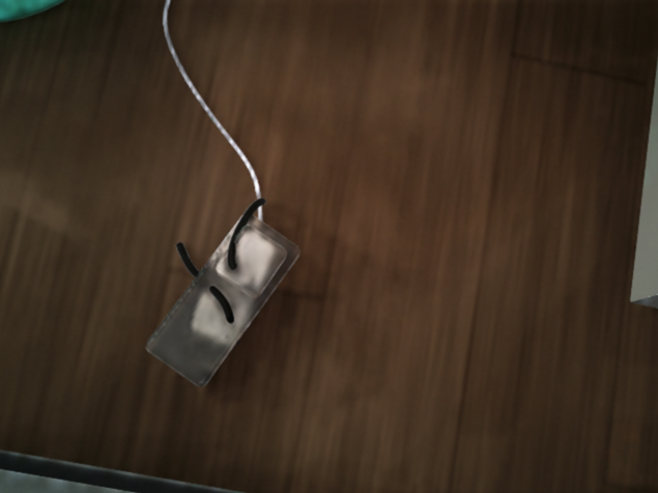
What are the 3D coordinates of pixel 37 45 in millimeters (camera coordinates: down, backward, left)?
(-211, -871, 305)

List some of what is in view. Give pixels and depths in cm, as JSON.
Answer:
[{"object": "grey rectangular box", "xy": [252, 259], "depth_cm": 79.2}]

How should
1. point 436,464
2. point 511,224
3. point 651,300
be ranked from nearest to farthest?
point 651,300 < point 436,464 < point 511,224

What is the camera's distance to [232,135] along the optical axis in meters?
0.875

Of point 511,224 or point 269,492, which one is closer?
point 269,492

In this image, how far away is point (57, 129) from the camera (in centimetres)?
85.6

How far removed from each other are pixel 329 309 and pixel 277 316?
54 millimetres

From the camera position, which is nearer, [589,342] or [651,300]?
[651,300]

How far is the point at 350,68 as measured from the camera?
0.904 metres

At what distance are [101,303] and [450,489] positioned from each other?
396 mm

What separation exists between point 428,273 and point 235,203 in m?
0.215

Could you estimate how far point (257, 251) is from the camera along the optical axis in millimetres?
794

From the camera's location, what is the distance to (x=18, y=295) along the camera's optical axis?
0.821 meters

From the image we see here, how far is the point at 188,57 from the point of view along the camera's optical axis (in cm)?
88.6

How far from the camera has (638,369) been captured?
2.869 ft

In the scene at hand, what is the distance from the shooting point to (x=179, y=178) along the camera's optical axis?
86.0cm

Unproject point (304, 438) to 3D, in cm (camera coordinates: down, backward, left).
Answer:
(19.1, -82.4, 2.5)

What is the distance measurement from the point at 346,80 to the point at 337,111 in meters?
0.037
